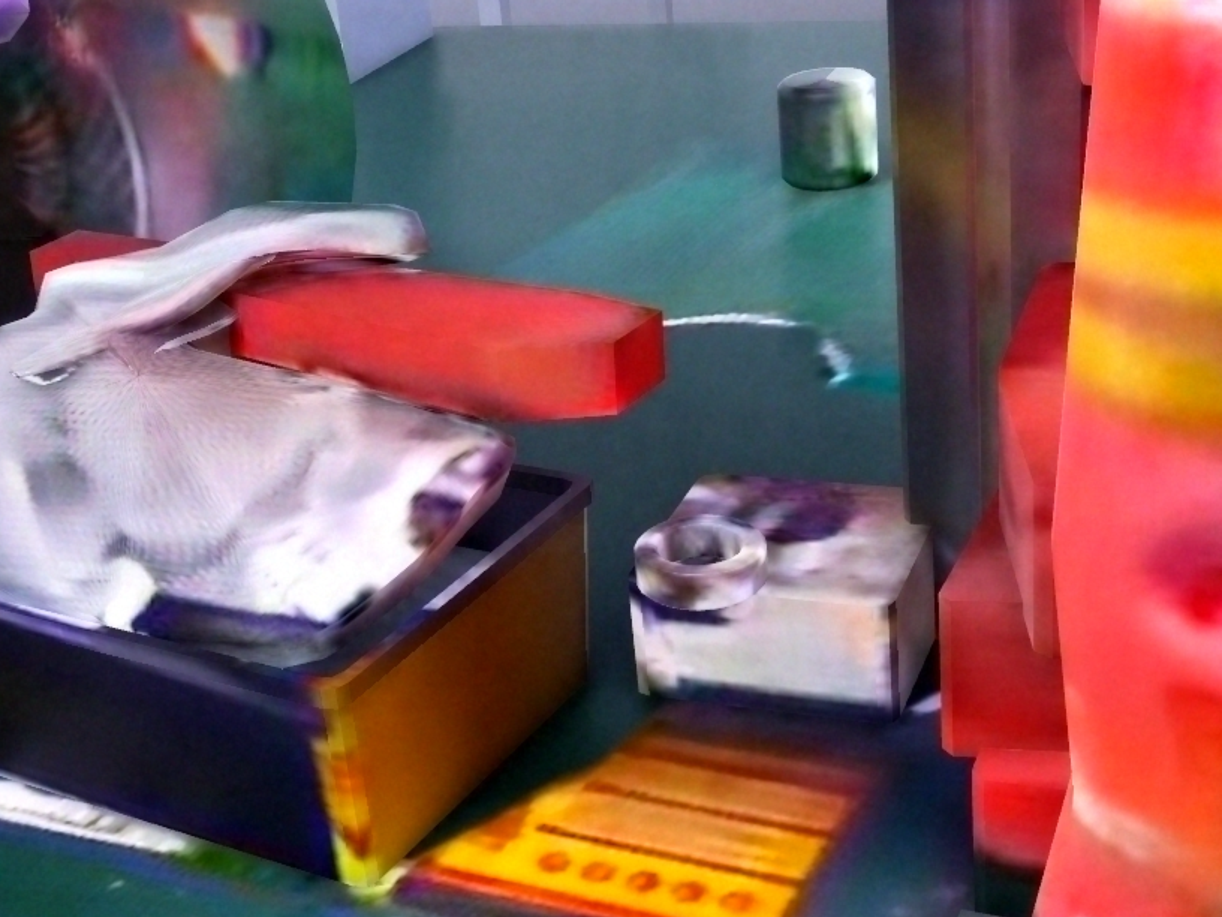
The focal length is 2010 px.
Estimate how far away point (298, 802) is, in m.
0.570
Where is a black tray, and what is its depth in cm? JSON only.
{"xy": [336, 803], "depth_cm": 56.1}
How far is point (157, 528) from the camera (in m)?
0.623
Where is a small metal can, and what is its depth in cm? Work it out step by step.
Location: (816, 162)
Endpoints: (825, 67), (830, 191)
Apparent size = √((830 − 825)² + (191 − 67)²) = 124 px
Actual size ≈ 7.2 cm
Depth = focal length × actual size ÷ apparent size = 2010 × 7.2 ÷ 124 = 116.7 cm
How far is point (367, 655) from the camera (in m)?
0.552
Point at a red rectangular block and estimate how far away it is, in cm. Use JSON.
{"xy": [402, 315], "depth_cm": 63.0}
